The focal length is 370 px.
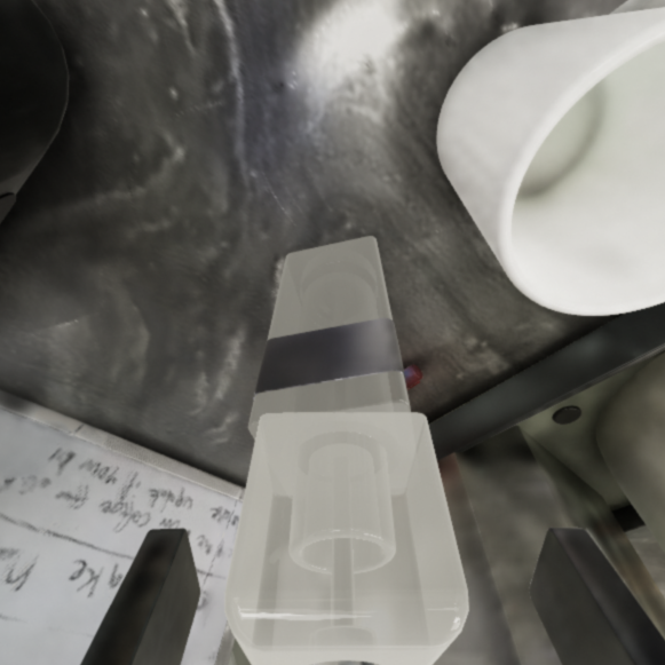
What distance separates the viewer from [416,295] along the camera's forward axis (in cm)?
20.4

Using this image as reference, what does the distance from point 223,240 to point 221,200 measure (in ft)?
0.066

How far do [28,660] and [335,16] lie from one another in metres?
0.358

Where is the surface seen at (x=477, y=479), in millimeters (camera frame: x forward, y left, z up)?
(223, -87, -87)

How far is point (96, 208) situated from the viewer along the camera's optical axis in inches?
6.73

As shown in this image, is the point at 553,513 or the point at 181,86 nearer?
the point at 181,86

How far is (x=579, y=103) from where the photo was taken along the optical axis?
14.1 cm

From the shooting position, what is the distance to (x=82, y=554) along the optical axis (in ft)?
0.805

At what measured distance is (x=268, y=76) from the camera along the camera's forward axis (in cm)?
13.9

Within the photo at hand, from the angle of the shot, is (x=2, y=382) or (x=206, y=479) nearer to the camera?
(x=2, y=382)

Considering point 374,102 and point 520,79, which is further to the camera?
point 374,102

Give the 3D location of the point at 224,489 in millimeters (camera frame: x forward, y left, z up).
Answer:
(317, 92, -133)

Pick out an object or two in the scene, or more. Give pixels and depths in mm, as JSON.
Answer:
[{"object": "translucent rectangular container", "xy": [349, 323], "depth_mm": 130}]

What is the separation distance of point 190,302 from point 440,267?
0.137m

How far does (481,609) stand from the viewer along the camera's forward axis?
18.0cm

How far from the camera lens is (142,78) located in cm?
13.9

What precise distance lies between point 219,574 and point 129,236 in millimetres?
261

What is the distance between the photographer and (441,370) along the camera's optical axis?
24.1cm
